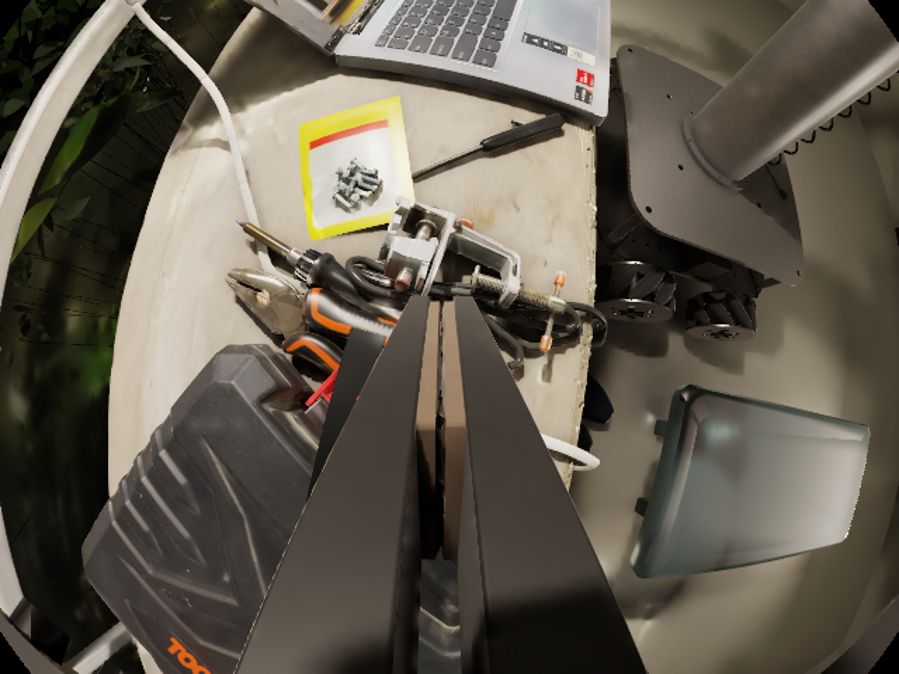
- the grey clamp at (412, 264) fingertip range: 119 mm.
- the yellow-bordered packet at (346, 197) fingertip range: 199 mm.
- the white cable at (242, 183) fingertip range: 239 mm.
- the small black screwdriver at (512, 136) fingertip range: 227 mm.
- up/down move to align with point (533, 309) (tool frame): Down by 36 mm.
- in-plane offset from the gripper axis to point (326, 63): Left by 104 mm, up by 168 mm.
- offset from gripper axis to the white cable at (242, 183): Left by 147 mm, up by 56 mm.
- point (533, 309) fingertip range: 164 mm.
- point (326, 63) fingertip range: 323 mm.
